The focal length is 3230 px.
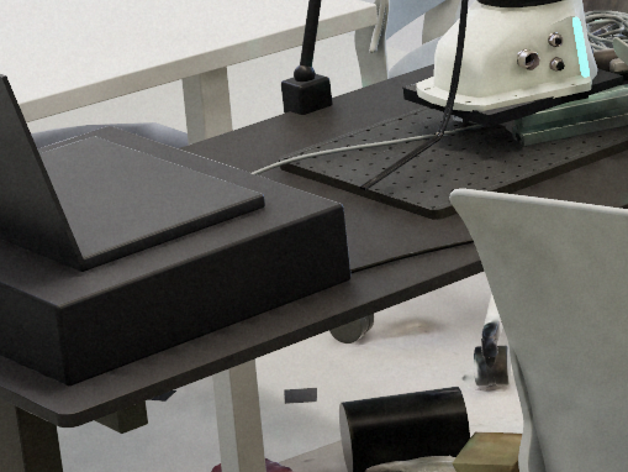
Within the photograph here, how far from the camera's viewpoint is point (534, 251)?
121.96 inches

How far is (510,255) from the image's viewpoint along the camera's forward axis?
3147 millimetres

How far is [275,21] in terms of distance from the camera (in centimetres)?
431.5

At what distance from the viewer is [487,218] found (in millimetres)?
3106

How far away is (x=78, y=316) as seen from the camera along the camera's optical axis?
3.28 m

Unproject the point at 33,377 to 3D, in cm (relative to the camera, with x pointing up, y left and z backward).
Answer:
(-14.5, 28.7, -332.7)

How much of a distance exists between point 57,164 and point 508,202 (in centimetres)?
76.6

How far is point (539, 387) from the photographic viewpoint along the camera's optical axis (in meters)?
3.27

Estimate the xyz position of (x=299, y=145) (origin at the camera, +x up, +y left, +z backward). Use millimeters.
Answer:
(110, 18, -3940)

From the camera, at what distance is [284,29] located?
168.36 inches

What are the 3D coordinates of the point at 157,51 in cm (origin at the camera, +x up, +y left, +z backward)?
(24.0, 20.4, -422.5)

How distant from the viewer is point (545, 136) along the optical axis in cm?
381.0

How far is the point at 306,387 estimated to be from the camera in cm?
504.2

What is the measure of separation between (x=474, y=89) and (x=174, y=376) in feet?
2.23
